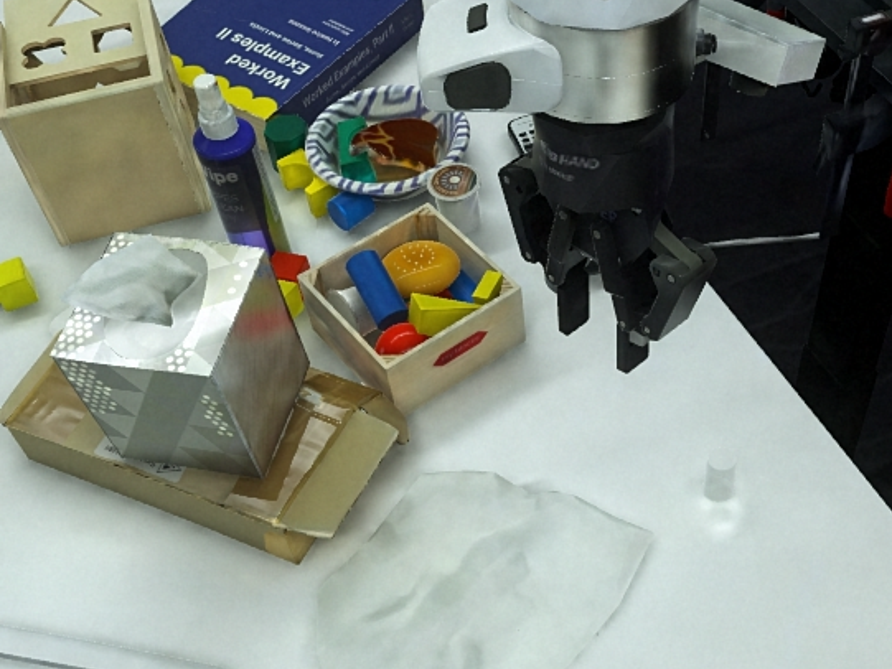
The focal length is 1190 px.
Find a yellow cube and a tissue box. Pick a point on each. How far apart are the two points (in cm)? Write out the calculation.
Yellow cube: pixel (18, 294), depth: about 103.5 cm
Tissue box: pixel (162, 328), depth: about 77.4 cm
Offset across the image: about 21.7 cm
Depth offset = 103.5 - 77.4 = 26.1 cm
Total distance = sqrt(offset across the image^2 + depth offset^2) = sqrt(21.7^2 + 26.1^2) = 33.9 cm
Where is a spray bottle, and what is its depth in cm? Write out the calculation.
Location: (230, 191)
Edges: (214, 200), (270, 182)
Size in the image = sqrt((270 - 214)^2 + (200 - 182)^2) = 59 px
True size: about 4.8 cm
Depth = focal length * true size / size in the image = 1190 * 4.8 / 59 = 96.8 cm
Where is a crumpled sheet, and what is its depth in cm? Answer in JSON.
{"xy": [523, 561], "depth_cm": 86.8}
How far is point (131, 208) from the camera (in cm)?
107.5
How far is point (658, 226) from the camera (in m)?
0.611
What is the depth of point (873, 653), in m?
0.813
